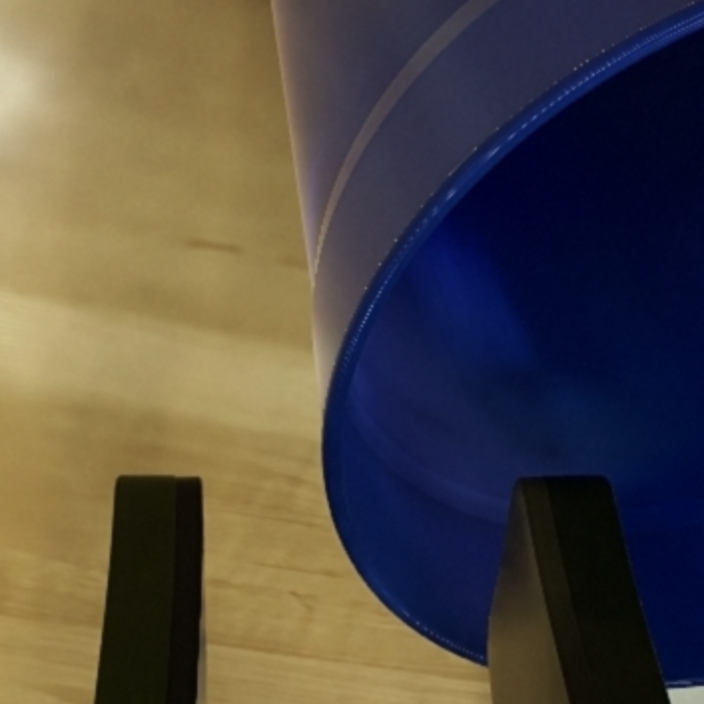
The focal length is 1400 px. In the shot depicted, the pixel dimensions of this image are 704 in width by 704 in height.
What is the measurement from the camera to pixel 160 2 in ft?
0.85

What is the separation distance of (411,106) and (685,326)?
0.280 feet

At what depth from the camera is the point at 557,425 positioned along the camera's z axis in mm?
185

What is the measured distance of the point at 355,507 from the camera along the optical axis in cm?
13.9

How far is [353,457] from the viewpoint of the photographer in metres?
0.15

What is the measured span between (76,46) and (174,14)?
1.9cm

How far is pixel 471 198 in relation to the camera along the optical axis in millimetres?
217

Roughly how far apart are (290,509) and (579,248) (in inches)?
6.39

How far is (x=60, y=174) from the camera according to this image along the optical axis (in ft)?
0.91

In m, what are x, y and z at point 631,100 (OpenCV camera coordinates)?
(0.044, -0.039, 0.225)

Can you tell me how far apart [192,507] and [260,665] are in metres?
0.30

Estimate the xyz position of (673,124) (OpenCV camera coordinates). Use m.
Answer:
(0.048, -0.034, 0.217)

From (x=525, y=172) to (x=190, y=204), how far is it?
0.292 feet

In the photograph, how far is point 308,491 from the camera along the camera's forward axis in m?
0.35

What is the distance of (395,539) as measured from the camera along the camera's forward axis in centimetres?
15.0

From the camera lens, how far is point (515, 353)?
0.19 m

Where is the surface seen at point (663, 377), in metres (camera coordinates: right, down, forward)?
(0.041, 0.004, 0.191)

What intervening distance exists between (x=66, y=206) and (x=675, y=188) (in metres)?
0.13
